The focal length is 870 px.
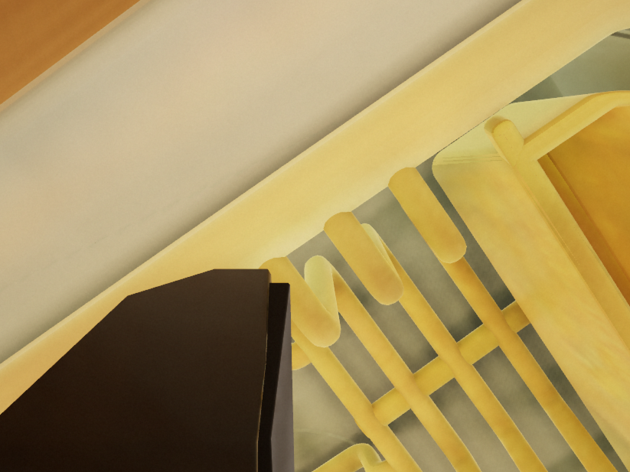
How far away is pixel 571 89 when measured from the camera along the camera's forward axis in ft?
0.446

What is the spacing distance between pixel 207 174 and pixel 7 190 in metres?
0.022

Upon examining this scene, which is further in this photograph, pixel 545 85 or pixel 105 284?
pixel 545 85

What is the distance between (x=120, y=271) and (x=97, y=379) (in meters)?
0.042

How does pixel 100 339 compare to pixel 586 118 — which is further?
pixel 586 118

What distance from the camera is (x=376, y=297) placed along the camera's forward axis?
0.092 meters

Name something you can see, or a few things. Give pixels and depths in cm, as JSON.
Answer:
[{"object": "yellow dish rack", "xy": [602, 194], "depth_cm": 11.9}]

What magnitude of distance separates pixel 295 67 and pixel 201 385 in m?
0.046

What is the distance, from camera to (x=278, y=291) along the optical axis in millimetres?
69

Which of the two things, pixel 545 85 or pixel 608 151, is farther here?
pixel 545 85

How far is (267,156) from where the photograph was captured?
0.309 ft

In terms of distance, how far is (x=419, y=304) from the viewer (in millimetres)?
133

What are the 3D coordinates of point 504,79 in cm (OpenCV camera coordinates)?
(1.9, -1.5, 8.5)

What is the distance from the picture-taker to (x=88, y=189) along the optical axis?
95 mm

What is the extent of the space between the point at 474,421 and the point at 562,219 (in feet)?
0.263

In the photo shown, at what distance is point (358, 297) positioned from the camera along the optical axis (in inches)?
6.08

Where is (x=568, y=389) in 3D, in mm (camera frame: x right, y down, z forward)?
(47, 28, 159)

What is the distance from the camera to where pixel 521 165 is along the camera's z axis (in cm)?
8.8
